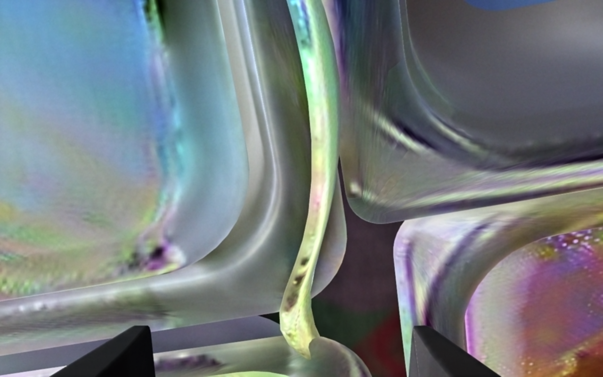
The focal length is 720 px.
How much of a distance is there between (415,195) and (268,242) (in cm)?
4.1

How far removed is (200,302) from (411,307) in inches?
2.40

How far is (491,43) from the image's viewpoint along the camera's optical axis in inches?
9.15

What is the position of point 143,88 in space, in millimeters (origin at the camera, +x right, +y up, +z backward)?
(-38, 24, -175)

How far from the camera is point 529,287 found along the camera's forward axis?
23.5 cm

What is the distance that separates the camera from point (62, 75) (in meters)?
0.17

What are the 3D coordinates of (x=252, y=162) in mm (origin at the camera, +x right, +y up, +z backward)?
(-15, 8, -218)

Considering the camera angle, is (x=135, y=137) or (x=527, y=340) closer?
(x=135, y=137)

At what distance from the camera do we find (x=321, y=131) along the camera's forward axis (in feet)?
0.55

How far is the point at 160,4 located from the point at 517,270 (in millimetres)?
139

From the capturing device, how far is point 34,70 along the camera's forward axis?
170 millimetres

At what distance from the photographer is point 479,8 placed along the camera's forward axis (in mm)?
230

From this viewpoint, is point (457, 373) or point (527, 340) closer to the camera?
point (457, 373)

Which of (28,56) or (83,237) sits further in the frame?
(83,237)

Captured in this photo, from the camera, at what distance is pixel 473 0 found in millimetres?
229

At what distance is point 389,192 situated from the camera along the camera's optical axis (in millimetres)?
192
